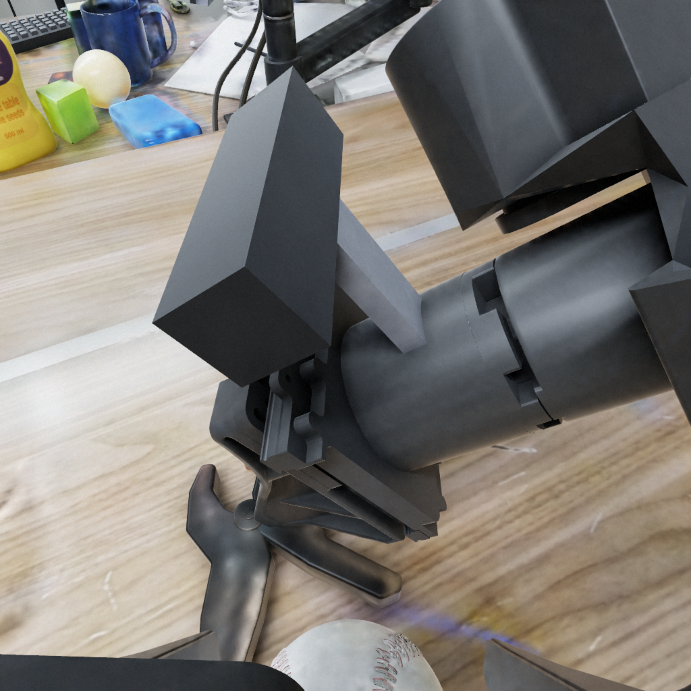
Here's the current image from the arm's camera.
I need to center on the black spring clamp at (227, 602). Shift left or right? Left.
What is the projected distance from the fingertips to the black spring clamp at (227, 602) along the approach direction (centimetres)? About 7 centimetres.
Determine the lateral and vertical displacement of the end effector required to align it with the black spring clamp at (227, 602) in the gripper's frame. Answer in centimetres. Left: 6 centimetres and down: 6 centimetres.
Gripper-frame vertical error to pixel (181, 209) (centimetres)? Up: 8 centimetres.
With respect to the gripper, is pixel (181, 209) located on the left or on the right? Left.
